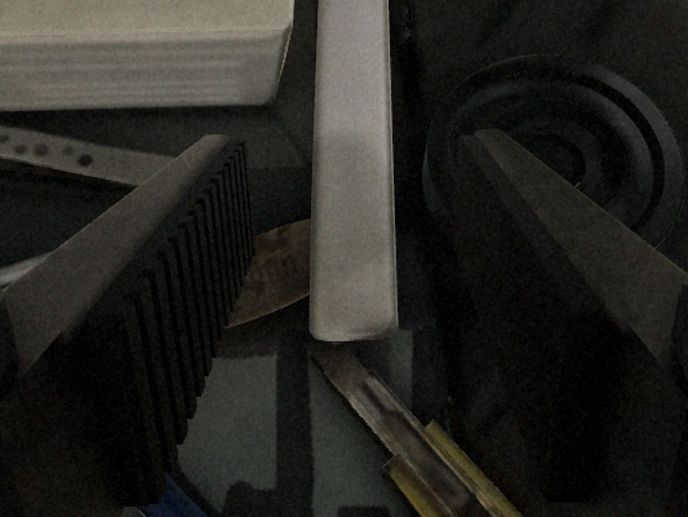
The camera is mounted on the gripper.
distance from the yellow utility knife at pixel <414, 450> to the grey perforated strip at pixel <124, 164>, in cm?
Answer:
Around 10.3 centimeters, point to point.
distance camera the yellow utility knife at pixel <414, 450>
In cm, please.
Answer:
Looks like 13.5 centimeters.
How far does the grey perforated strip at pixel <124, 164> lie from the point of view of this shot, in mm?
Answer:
169 millimeters.
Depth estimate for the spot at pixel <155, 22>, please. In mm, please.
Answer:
Depth: 153 millimeters.
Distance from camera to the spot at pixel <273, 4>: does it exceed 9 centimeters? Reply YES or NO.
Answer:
YES
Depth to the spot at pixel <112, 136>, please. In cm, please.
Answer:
Roughly 17.9 centimeters from the viewpoint.
